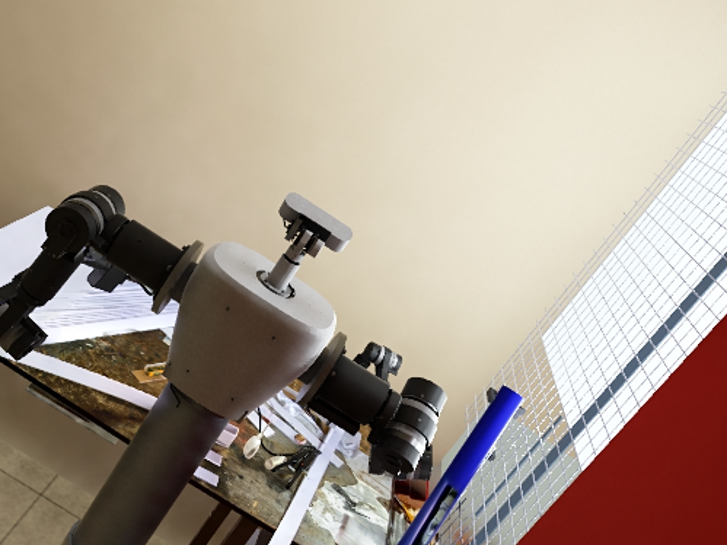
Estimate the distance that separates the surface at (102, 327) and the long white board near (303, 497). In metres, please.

That's roughly 0.77 meters.

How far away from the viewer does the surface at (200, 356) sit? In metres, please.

Approximately 1.59 meters.

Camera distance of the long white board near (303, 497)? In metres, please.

Roughly 2.22 meters.

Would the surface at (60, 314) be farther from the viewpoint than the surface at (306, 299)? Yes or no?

Yes.

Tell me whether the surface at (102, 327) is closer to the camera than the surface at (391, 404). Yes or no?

No.

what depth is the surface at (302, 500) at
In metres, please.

Close to 2.21 meters.

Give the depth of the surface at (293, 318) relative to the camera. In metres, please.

About 1.55 meters from the camera.

